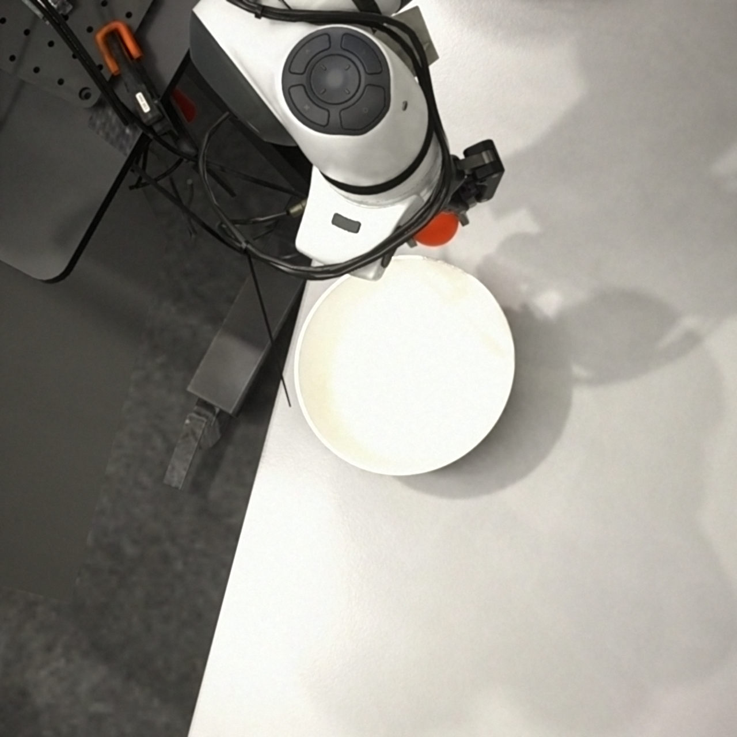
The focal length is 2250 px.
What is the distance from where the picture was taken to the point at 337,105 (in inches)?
55.39

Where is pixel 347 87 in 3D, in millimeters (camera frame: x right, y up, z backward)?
(-13, 176, -1407)

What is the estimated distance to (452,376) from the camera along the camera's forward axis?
71.79 inches

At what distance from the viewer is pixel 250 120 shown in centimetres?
147.5

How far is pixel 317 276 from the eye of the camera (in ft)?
5.059

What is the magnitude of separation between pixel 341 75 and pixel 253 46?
7.2cm

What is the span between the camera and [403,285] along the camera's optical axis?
1.818m

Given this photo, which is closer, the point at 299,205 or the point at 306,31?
the point at 306,31

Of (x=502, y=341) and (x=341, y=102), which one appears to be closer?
(x=341, y=102)

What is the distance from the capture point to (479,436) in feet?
5.807

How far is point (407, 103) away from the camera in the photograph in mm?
1427

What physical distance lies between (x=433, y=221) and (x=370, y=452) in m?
0.201

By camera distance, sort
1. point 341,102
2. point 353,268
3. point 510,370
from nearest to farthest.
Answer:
point 341,102, point 353,268, point 510,370

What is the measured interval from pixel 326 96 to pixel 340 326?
0.438 metres

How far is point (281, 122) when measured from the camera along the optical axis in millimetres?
1467

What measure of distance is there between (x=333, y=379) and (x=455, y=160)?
0.846 feet

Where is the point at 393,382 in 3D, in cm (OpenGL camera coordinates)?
(2.0, -1.1, -183.5)
